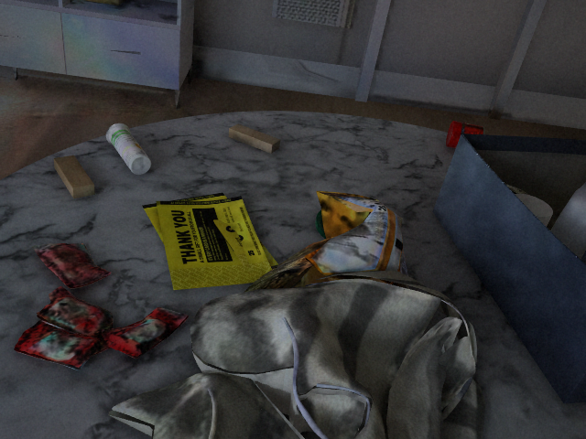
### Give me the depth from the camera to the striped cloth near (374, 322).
roughly 0.454 meters

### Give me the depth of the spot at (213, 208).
roughly 0.638 meters

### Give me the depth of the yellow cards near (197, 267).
roughly 0.547 meters

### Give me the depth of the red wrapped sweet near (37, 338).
roughly 0.433 meters

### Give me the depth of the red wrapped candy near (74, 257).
roughly 0.523 meters

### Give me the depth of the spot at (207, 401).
roughly 0.373 meters

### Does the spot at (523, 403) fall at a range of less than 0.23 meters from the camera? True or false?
false

